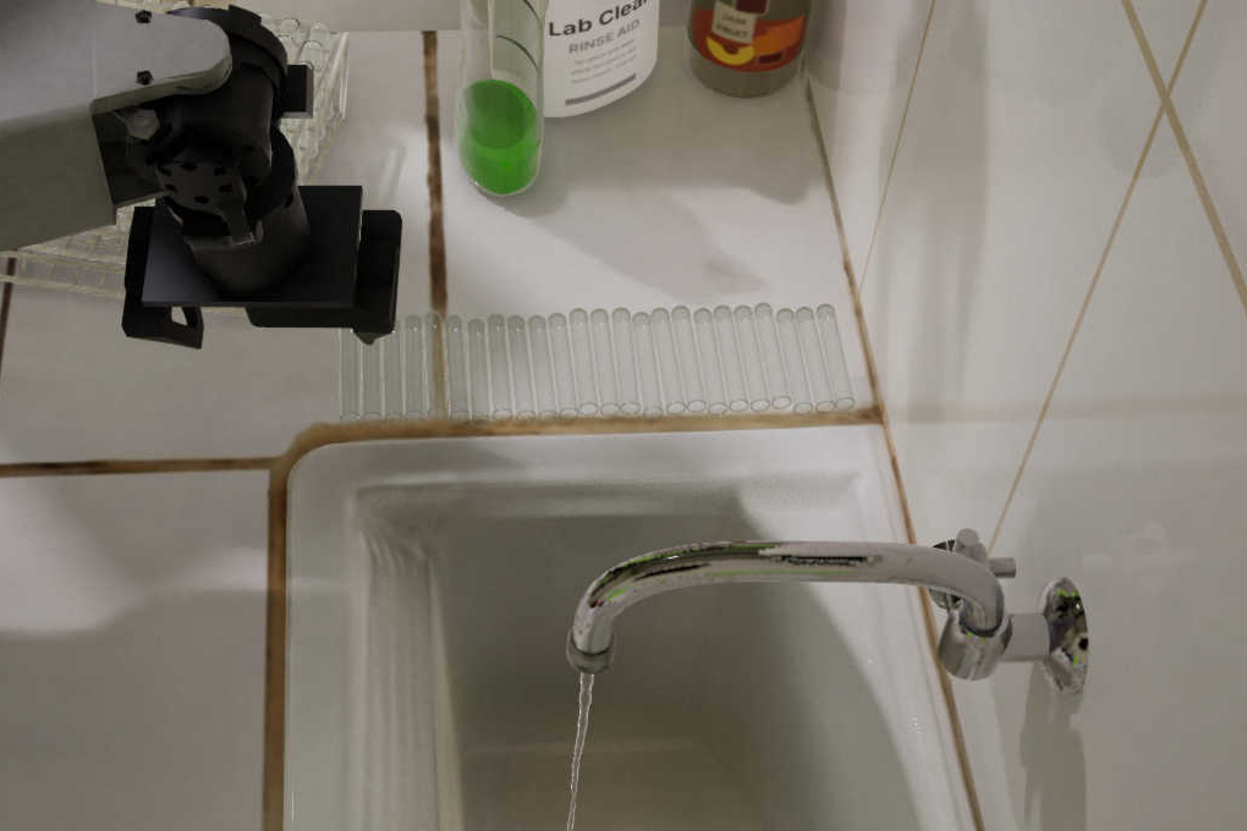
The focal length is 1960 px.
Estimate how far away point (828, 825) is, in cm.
109.4
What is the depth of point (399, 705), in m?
0.992
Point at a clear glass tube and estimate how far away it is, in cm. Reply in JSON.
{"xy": [346, 340], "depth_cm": 110.1}
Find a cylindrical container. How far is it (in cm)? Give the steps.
Location: (726, 5)
Edges: (689, 1), (809, 20)
Apparent size = sqrt((809 - 689)**2 + (20 - 1)**2) = 121 px
Real size ~ 7.5 cm
Depth = focal length * real size / apparent size = 1960 * 7.5 / 121 = 121.5 cm
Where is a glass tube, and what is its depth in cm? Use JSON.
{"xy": [515, 330], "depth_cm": 110.9}
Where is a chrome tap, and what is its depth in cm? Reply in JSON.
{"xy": [1049, 638], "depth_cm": 79.2}
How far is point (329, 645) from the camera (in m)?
0.984
